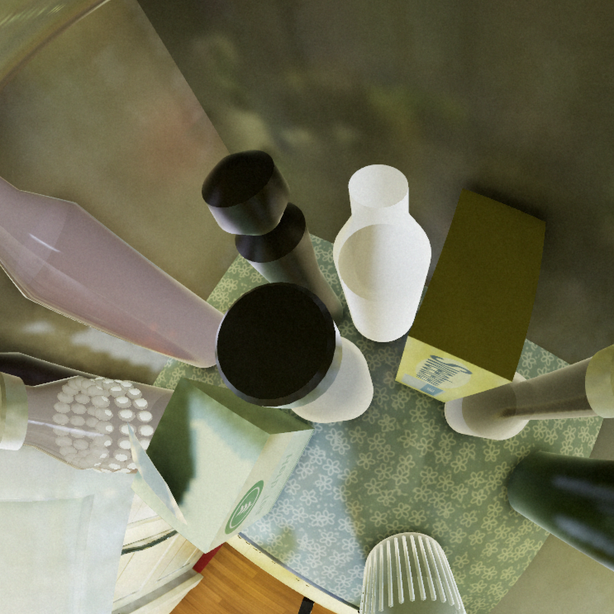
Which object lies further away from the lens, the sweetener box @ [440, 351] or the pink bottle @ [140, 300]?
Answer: pink bottle
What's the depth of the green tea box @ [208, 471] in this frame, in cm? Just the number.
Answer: 14.9
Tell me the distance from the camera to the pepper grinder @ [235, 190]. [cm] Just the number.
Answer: 11.1
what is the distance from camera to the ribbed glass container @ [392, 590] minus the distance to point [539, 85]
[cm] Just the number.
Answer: 5.0
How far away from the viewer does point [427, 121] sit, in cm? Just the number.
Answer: 11.6
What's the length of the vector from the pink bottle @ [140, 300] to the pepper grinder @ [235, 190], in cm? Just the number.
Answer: 10.8
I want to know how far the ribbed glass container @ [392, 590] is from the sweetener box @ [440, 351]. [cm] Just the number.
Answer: 14.6
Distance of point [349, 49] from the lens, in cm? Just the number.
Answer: 10.0
